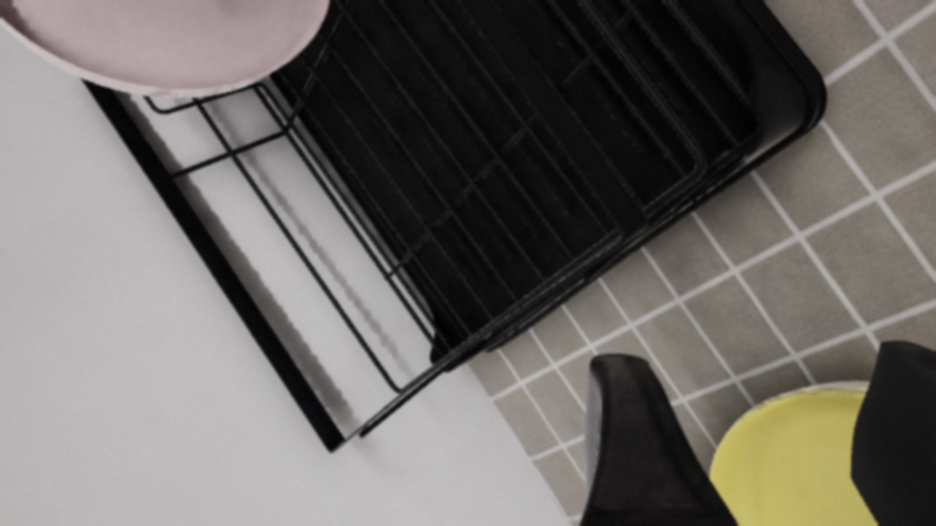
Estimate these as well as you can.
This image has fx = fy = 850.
> Figure out the distance from the fingertips to the black dish rack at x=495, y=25.
a) 36 cm
b) 17 cm
b
> the 3d offset from hand to the spot at x=789, y=418 in hand frame
a) 12 cm right, then 15 cm down, then 22 cm forward
b) 12 cm right, then 15 cm up, then 22 cm forward
c) 12 cm left, then 15 cm down, then 22 cm forward
d) 12 cm left, then 15 cm up, then 22 cm forward
a
> Is the gripper going to be short of the spot at x=663, y=31 even after moving 40 cm in the direction it points?
a) Yes
b) No
b
> If I want the jaws centered on the spot at x=663, y=31 vertically in the wrist view, how far up or down do I go?
a) 2 cm down
b) 2 cm up
b
> How close are the fingertips to the spot at x=663, y=62, distance-wise?
a) 26 cm
b) 12 cm
c) 54 cm
d) 6 cm
a
